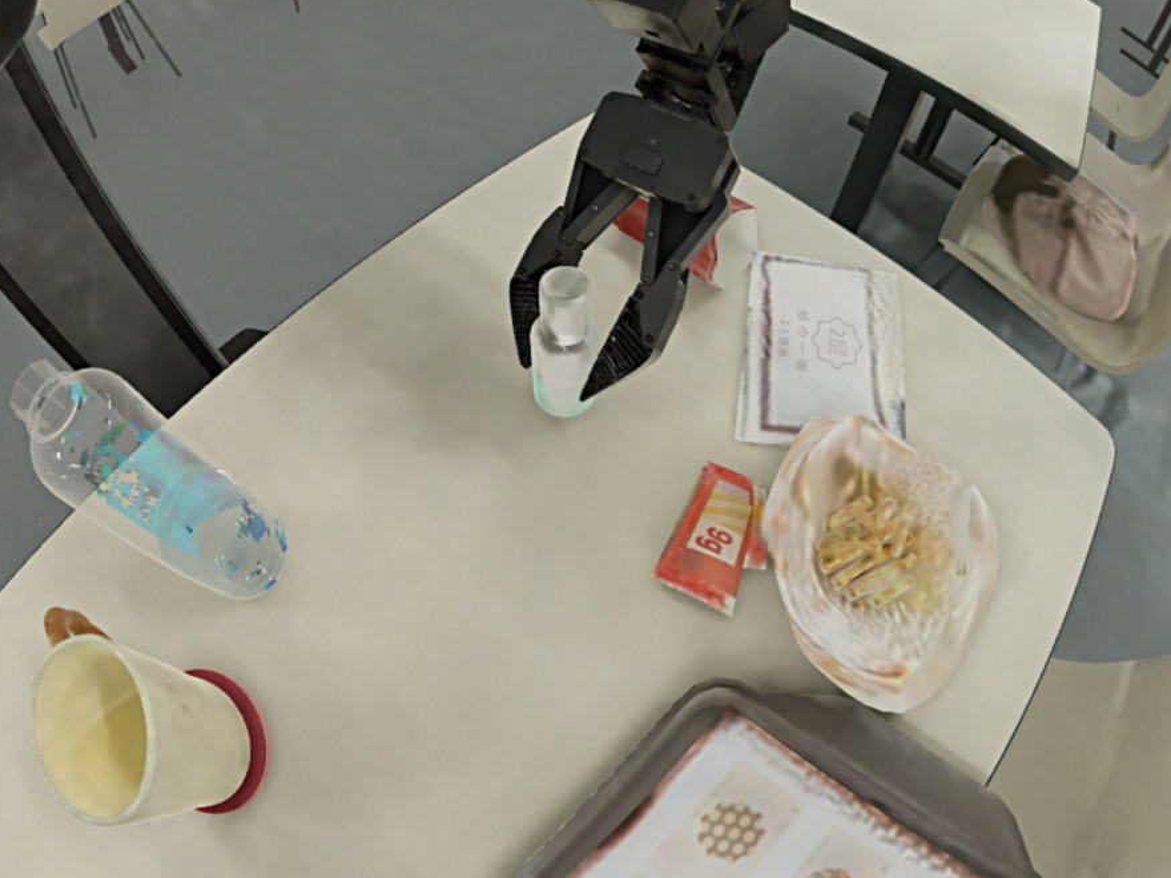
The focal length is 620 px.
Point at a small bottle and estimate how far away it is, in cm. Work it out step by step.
Pixel: (556, 355)
Edges: (532, 367), (593, 366)
Size in the image = sqrt((593 - 532)**2 + (367 - 366)**2) = 61 px
Real size ~ 3.6 cm
Distance from the camera = focal length * real size / size in the image = 620 * 3.6 / 61 = 36.6 cm
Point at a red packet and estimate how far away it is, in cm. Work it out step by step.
Pixel: (708, 562)
Edges: (679, 517), (766, 559)
Size in the image = sqrt((766 - 679)**2 + (559 - 517)**2) = 97 px
Real size ~ 5.8 cm
Distance from the camera = focal length * real size / size in the image = 620 * 5.8 / 97 = 37.1 cm
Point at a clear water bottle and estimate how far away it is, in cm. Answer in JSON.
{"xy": [188, 523], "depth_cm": 23.2}
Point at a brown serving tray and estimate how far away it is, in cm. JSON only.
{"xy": [933, 809], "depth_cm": 24.9}
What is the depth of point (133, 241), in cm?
49.3
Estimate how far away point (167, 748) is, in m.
0.181
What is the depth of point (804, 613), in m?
0.294
